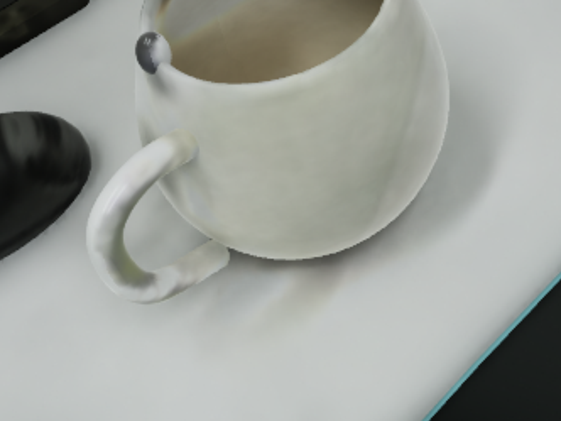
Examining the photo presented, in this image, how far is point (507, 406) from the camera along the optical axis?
0.921ft

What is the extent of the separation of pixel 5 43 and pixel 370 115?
0.795 ft

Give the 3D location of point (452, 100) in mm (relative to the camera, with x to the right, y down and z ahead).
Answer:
(75, -49, 369)

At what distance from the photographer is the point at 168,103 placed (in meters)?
0.27

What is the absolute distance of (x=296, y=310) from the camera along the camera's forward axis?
1.058 ft

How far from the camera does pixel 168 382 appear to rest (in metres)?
0.31

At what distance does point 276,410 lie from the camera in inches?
11.89

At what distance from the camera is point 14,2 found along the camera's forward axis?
43.5cm

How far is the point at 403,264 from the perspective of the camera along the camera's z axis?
0.33 m

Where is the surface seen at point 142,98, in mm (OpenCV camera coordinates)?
(-47, -38, 282)

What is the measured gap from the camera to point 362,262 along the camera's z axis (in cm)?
33.0
